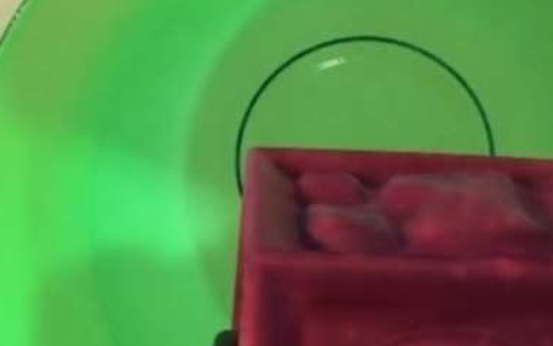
The distance between the lens and the surface at (314, 204) is 16.8 cm.
Between the surface at (365, 329) and the surface at (391, 162), the lens is nearest to the surface at (365, 329).
The surface at (355, 306) lies at roughly 14.6 cm from the camera.
The surface at (536, 238) sits 15.8 cm from the camera.
The camera is separated from the surface at (294, 310) by 14.5 cm.
